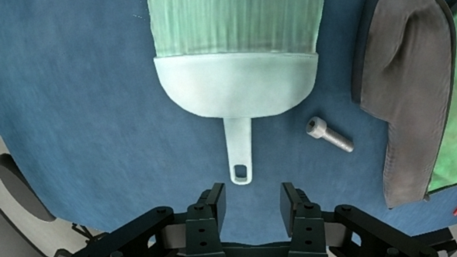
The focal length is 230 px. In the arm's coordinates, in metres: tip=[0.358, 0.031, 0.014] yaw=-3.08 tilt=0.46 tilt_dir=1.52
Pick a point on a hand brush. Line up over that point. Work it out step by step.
Hand brush: at (219, 54)
Spot straight below the gripper: (256, 142)
Gap right in the image ≈ -0.025 m
Gap up in the image ≈ 0.082 m
Image right, in the arm's axes = (cos(yaw), sin(yaw)) = (cos(-3.08), sin(-3.08)) = (-0.998, -0.062)
Image up, in the arm's axes = (-sin(yaw), cos(yaw)) = (0.062, -0.998)
Move = gap right * image right + gap up * image up = -0.025 * (-0.998, -0.062) + 0.082 * (0.062, -0.998) = (0.030, -0.080) m
Target = tip + move = (0.358, 0.031) + (0.030, -0.080) = (0.388, -0.049) m
Length of the move = sqrt(0.030^2 + (-0.080)^2) = 0.085 m
Lined up before the move (within 0.02 m)? 0.085 >= 0.02, so no
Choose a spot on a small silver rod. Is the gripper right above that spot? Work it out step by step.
Small silver rod: at (320, 129)
Spot straight below the gripper: (256, 142)
Gap right in the image ≈ 0.051 m
Gap up in the image ≈ 0.025 m
Image right, in the arm's axes = (cos(yaw), sin(yaw)) = (cos(-3.08), sin(-3.08)) = (-0.998, -0.062)
Image up, in the arm's axes = (-sin(yaw), cos(yaw)) = (0.062, -0.998)
Move = gap right * image right + gap up * image up = 0.051 * (-0.998, -0.062) + 0.025 * (0.062, -0.998) = (-0.049, -0.028) m
Target = tip + move = (0.358, 0.031) + (-0.049, -0.028) = (0.309, 0.003) m
Length of the move = sqrt((-0.049)^2 + (-0.028)^2) = 0.056 m
Lined up (within 0.02 m)? 0.056 >= 0.02, so no
